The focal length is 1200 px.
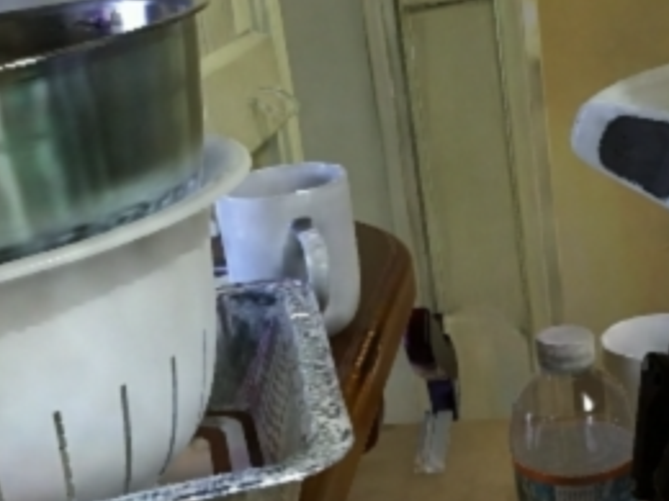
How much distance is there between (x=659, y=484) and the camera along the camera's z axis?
17.45 inches

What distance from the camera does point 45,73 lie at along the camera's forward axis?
16.27 inches

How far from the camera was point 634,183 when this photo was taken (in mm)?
382

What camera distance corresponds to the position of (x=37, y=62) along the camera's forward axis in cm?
41.1

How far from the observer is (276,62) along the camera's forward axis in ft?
3.978

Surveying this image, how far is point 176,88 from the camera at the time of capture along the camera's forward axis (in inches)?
18.61

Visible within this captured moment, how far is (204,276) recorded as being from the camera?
51.6 centimetres

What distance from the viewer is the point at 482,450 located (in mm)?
916

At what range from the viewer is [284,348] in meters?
0.614
